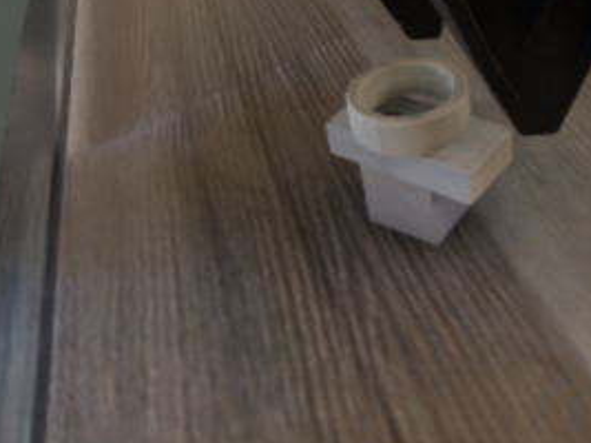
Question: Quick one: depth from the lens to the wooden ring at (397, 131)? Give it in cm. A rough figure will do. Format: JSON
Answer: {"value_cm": 25}

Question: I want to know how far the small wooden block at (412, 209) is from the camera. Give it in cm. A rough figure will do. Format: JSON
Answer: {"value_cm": 29}

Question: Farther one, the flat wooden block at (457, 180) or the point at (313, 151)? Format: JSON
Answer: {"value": "point at (313, 151)"}

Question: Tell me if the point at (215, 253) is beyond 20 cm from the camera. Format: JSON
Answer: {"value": true}

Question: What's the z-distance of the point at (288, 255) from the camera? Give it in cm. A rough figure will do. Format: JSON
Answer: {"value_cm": 30}

